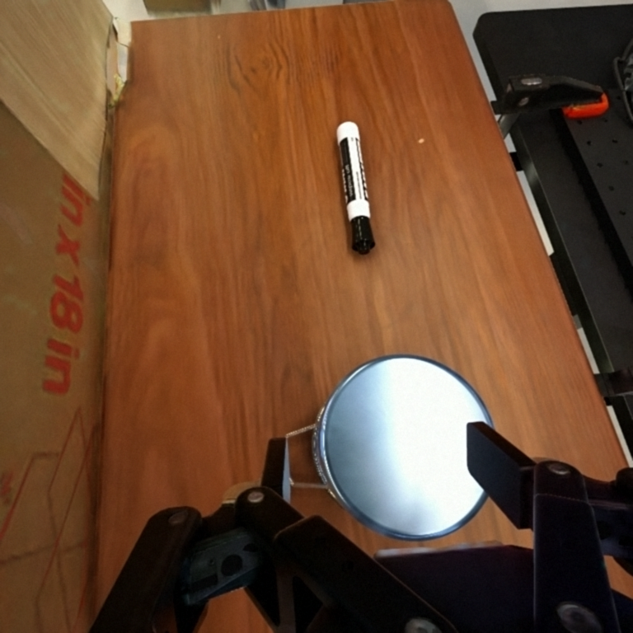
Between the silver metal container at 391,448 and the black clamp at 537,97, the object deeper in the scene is the black clamp.
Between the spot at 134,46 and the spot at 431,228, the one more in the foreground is the spot at 431,228.
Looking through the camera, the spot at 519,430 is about 262 millimeters away.
